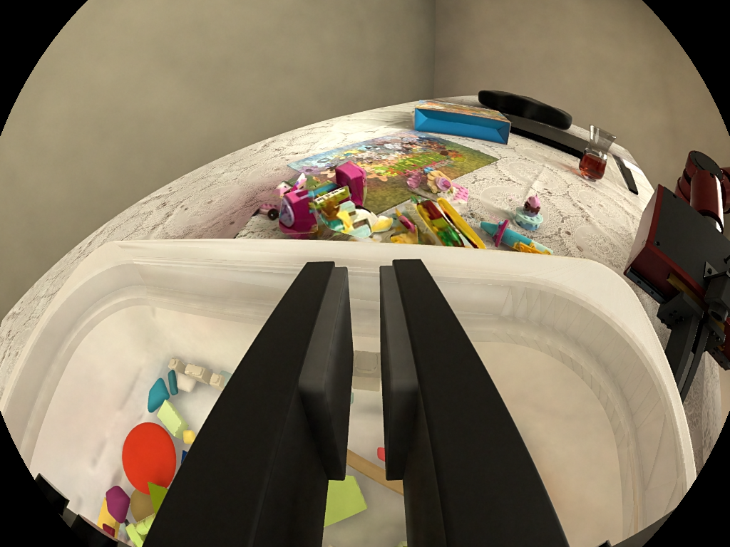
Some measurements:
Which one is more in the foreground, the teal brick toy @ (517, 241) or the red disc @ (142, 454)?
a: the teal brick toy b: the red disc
b
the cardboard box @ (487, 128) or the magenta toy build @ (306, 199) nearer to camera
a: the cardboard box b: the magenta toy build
b
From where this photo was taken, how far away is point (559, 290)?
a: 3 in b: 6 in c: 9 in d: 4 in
a
